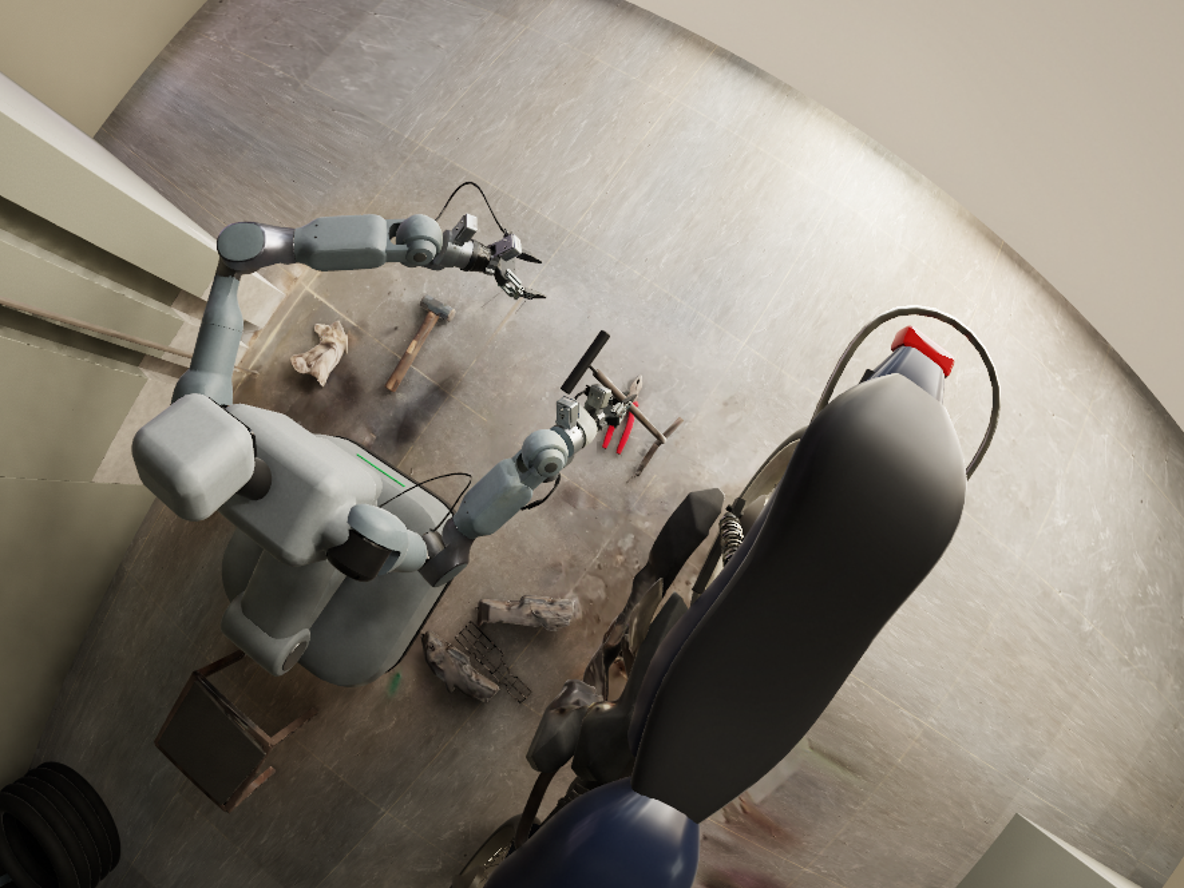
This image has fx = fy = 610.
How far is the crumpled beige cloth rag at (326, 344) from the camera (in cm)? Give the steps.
Actual span ≈ 19.5 cm
Edges: (305, 374), (341, 324)
Span in the image = √((341 - 305)² + (374 - 324)²) = 62 px
Depth = focal length × actual span / span in the image = 610 × 19.5 / 62 = 191.9 cm
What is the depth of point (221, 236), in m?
1.042
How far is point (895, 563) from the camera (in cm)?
78.2
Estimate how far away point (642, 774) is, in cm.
81.8
